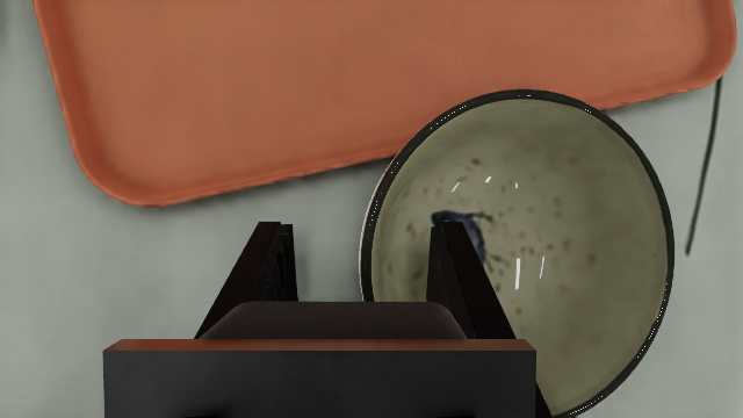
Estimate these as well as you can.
How much more must the gripper move forward for its fingers to be level with the point at (540,174)? A rough figure will do. Answer: 2 inches
Give the lateral move that would center the gripper on the point at (229,17). A rough figure will do. Answer: Left by 2 inches
In the wrist image, what vertical offset does the point at (229,17) have from the end effector's pointing axis? A rough figure will do. Answer: Up by 3 inches
how far till the fingertips are even with the point at (229,17)
A rough figure will do. Answer: 3 inches
remaining gripper advance to the point at (115,159)? A rough figure will do. Answer: 2 inches
You're trying to reach the point at (540,174). Move left or right? Answer: Right
Gripper vs the point at (115,159) in the camera picture: move up or move down to point straight at it? Answer: Up
The gripper needs to line up with the point at (115,159); what side-to-side move does that take? A rough figure will do. Answer: Left by 4 inches
